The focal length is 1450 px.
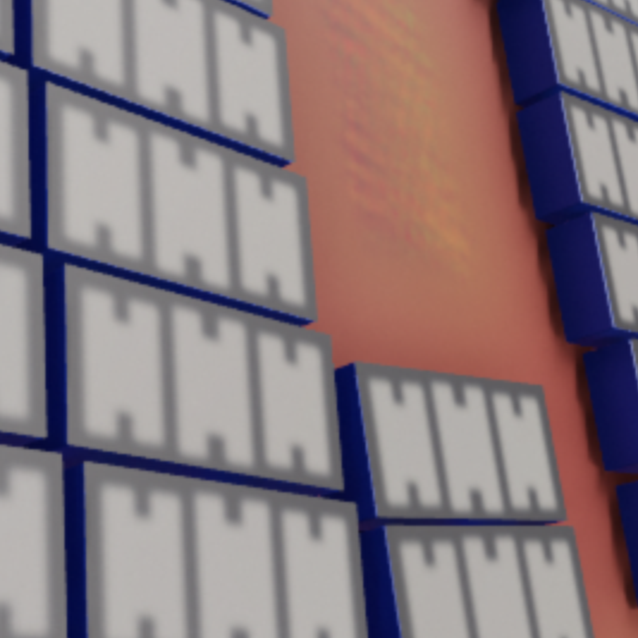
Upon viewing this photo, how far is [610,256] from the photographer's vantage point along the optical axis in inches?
9.65

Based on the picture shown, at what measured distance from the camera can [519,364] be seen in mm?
234

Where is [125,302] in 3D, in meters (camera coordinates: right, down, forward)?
(-0.022, -0.002, 0.160)

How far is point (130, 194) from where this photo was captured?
0.166 m

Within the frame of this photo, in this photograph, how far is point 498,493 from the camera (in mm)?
202

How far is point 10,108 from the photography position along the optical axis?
6.14 inches

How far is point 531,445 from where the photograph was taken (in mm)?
212

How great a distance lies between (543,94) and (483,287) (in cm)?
4.2

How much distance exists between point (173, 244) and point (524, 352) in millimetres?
85

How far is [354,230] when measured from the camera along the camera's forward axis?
21.2cm

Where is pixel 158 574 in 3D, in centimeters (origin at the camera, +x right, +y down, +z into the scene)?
(-1.7, 2.7, 15.3)

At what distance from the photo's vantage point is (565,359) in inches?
9.61

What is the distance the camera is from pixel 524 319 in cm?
23.9

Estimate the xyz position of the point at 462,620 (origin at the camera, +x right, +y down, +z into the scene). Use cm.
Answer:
(1.8, 3.9, 18.8)
